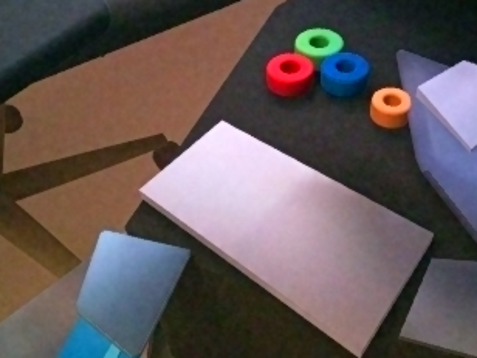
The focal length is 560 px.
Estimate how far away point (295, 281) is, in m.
0.296
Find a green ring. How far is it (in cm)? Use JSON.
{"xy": [307, 41], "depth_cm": 43.3}
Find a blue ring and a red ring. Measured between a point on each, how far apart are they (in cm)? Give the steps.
Blue ring: at (353, 70), depth ≈ 41.6 cm
Red ring: at (284, 81), depth ≈ 40.0 cm
Difference in the image plane ≈ 5.2 cm
Depth difference = 41.6 - 40.0 = 1.6 cm
Straight-line distance = √(difference in the image plane² + depth difference²) = √(5.2² + 1.6²) = 5.4 cm
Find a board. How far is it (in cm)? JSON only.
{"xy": [343, 292], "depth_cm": 29.2}
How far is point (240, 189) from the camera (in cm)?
33.9
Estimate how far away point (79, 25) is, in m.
0.392
